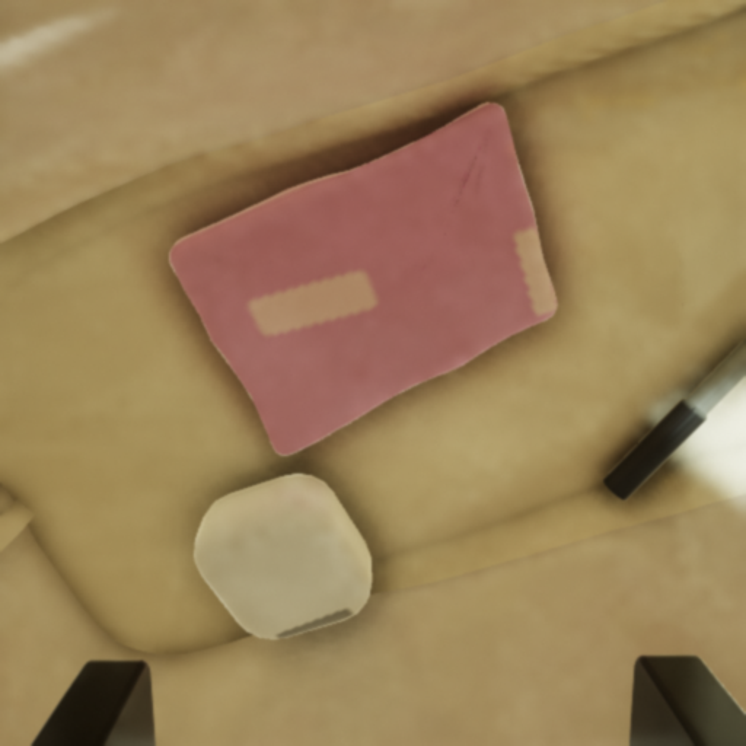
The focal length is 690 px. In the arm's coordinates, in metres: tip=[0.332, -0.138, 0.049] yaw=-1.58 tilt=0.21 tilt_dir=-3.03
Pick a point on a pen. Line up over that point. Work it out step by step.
Pen: at (640, 465)
Where the gripper would land: (374, 396)
Offset right in the picture ≈ 0.069 m
Offset up in the picture ≈ -0.016 m
Picture right, in the arm's axes = (cos(yaw), sin(yaw)) = (cos(-1.58), sin(-1.58)) = (-0.009, -1.000)
Picture up, in the arm's axes = (-sin(yaw), cos(yaw)) = (1.000, -0.009)
Move = offset right × picture right + offset up × picture up = 0.069 × (-0.009, -1.000) + (-0.016) × (1.000, -0.009) = (-0.017, -0.069) m
New position = tip + move = (0.332, -0.138) + (-0.017, -0.069) = (0.315, -0.207) m
Distance to move = √((-0.017)² + (-0.069)²) = 0.071 m
Lined up before the move (within 0.02 m)? 0.071 ≥ 0.02, so no
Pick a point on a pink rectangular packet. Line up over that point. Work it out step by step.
Pink rectangular packet: at (287, 277)
Where the gripper would land: (374, 396)
Offset right in the picture ≈ -0.020 m
Offset up in the picture ≈ 0.035 m
Picture right, in the arm's axes = (cos(yaw), sin(yaw)) = (cos(-1.58), sin(-1.58)) = (-0.009, -1.000)
Picture up, in the arm's axes = (-sin(yaw), cos(yaw)) = (1.000, -0.009)
Move = offset right × picture right + offset up × picture up = -0.020 × (-0.009, -1.000) + 0.035 × (1.000, -0.009) = (0.035, 0.020) m
New position = tip + move = (0.332, -0.138) + (0.035, 0.020) = (0.367, -0.118) m
Distance to move = √(0.035² + 0.020²) = 0.040 m
Lined up before the move (within 0.02 m)? 0.040 ≥ 0.02, so no
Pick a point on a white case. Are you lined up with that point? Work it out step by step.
White case: at (305, 557)
Where the gripper would land: (374, 396)
Offset right in the picture ≈ -0.018 m
Offset up in the picture ≈ -0.034 m
Picture right, in the arm's axes = (cos(yaw), sin(yaw)) = (cos(-1.58), sin(-1.58)) = (-0.009, -1.000)
Picture up, in the arm's axes = (-sin(yaw), cos(yaw)) = (1.000, -0.009)
Move = offset right × picture right + offset up × picture up = -0.018 × (-0.009, -1.000) + (-0.034) × (1.000, -0.009) = (-0.034, 0.018) m
New position = tip + move = (0.332, -0.138) + (-0.034, 0.018) = (0.298, -0.120) m
Distance to move = √((-0.034)² + 0.018²) = 0.038 m
Lined up (within 0.02 m)? 0.038 ≥ 0.02, so no
